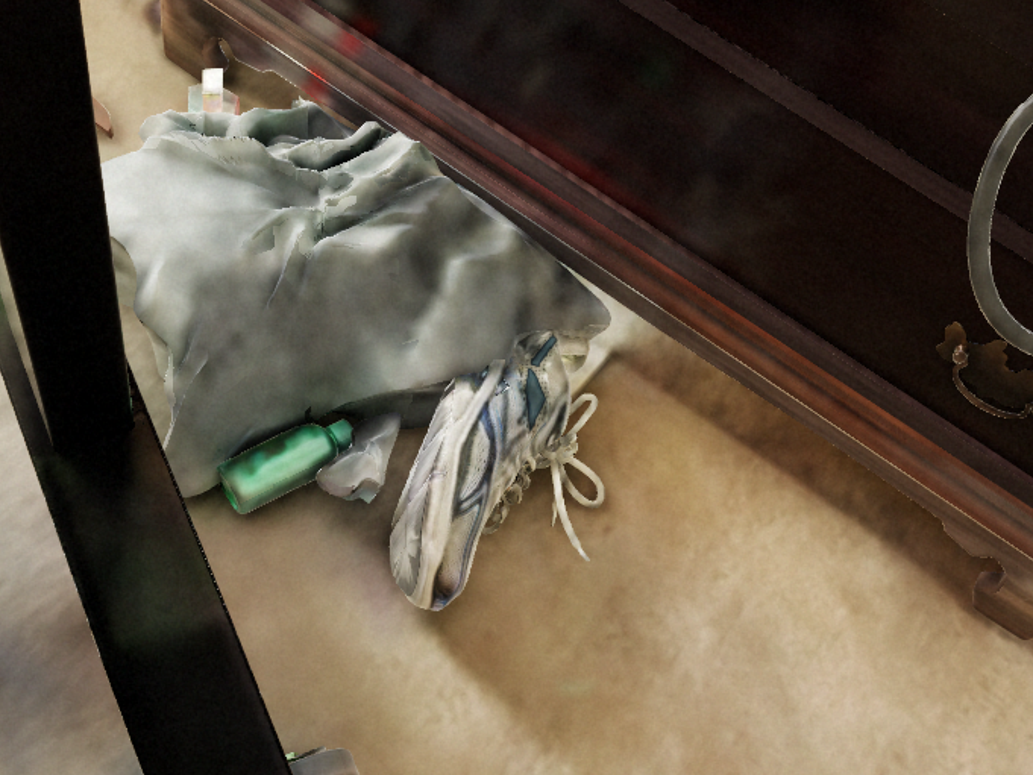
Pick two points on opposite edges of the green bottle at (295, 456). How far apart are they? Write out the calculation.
Real size ≈ 10.5 cm
Opposite edges: (224, 493), (353, 428)
Size in the image = √((353 - 224)² + (493 - 428)²) = 144 px
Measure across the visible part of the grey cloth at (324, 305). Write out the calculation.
Real size ≈ 29.0 cm
Opposite edges: (183, 113), (414, 428)
Size in the image = √((414 - 183)² + (428 - 113)²) = 391 px
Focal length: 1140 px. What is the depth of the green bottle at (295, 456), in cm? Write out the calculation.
Distance from the camera = focal length · real size / size in the image = 1140 · 10.5 / 144 = 83.1 cm
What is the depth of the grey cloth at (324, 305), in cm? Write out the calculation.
Distance from the camera = focal length · real size / size in the image = 1140 · 29.0 / 391 = 84.6 cm
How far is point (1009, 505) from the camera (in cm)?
83.9
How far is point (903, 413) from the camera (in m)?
0.841
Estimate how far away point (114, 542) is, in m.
0.669
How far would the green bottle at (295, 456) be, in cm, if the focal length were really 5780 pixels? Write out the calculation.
Distance from the camera = focal length · real size / size in the image = 5780 · 10.5 / 144 = 421.5 cm
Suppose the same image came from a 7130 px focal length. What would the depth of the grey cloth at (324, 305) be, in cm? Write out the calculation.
Distance from the camera = focal length · real size / size in the image = 7130 · 29.0 / 391 = 528.8 cm
